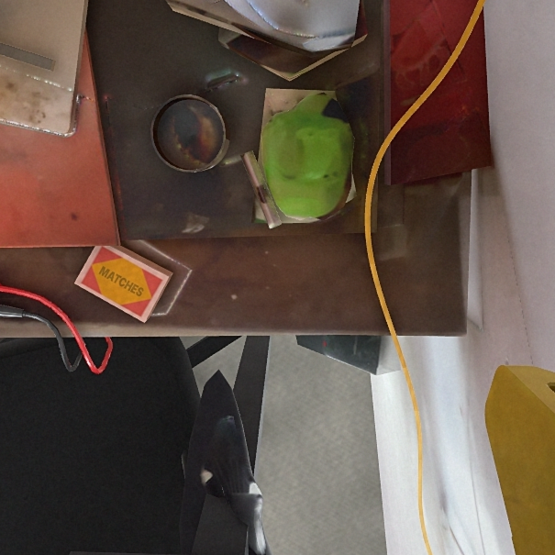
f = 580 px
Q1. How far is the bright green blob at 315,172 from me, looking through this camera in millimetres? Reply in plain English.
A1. It's about 342 mm away.

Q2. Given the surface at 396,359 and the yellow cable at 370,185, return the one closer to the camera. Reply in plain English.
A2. The yellow cable at 370,185, I think.

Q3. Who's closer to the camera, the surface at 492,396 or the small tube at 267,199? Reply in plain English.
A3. The nearer one is the surface at 492,396.

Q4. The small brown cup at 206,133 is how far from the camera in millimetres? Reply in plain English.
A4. 334 mm or so.

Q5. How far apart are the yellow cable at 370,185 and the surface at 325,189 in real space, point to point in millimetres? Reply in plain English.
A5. About 30 mm.

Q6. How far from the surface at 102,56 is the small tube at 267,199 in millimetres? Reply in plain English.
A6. Approximately 129 mm.

